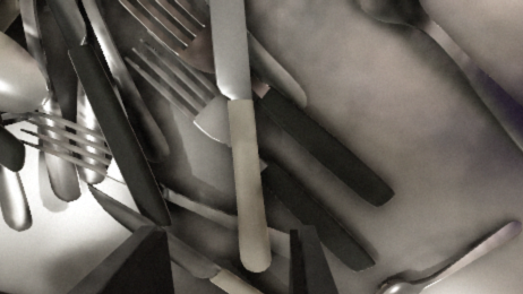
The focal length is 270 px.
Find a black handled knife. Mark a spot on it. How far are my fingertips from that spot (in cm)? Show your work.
Where the fingertips would meet: at (229, 265), depth ≈ 7.6 cm
Black handled knife: at (76, 32), depth ≈ 12.4 cm
Forward = object depth - fingertip depth = 12.4 - 7.6 = 4.8 cm
Right of the fingertips ≈ -7.8 cm
Down from the fingertips ≈ -8.8 cm
Total distance = √(forward² + right² + down²) = √(4.8² + (-7.8)² + (-8.8)²) = 12.7 cm
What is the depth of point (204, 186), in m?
0.17
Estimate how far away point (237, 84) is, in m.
0.14
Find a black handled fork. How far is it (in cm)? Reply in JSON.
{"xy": [299, 209], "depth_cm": 16.3}
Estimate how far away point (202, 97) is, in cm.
15.0
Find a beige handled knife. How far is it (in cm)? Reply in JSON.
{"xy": [253, 256], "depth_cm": 16.6}
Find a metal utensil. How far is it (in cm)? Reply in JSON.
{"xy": [411, 13], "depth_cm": 13.6}
